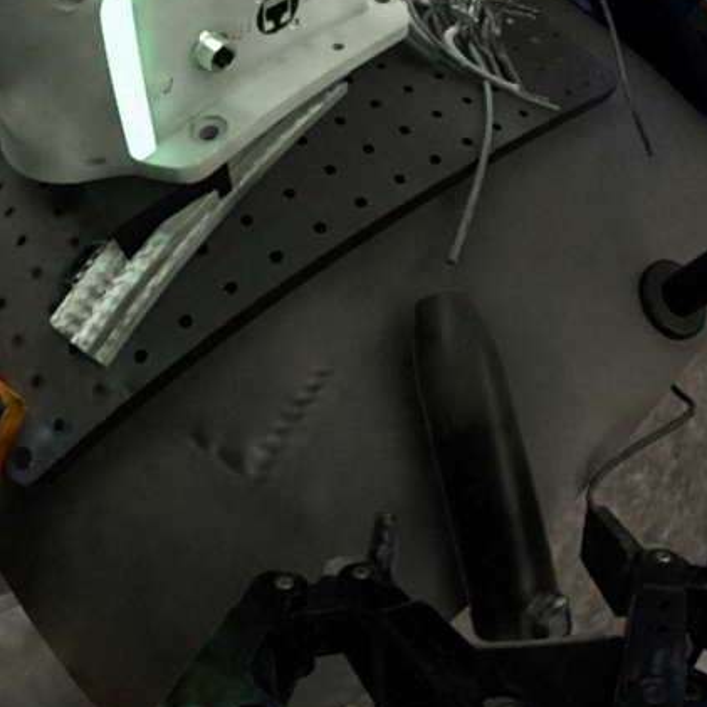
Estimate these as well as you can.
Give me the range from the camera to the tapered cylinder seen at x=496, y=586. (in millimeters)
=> 166 mm
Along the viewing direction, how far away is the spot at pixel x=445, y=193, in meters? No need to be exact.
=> 0.26 m
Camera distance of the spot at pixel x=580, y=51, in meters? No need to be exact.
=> 0.29 m
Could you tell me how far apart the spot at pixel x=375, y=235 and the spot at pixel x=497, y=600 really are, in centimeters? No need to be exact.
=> 18 cm
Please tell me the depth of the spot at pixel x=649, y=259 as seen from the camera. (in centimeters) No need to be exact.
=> 26 cm
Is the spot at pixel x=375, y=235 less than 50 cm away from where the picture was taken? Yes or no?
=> yes
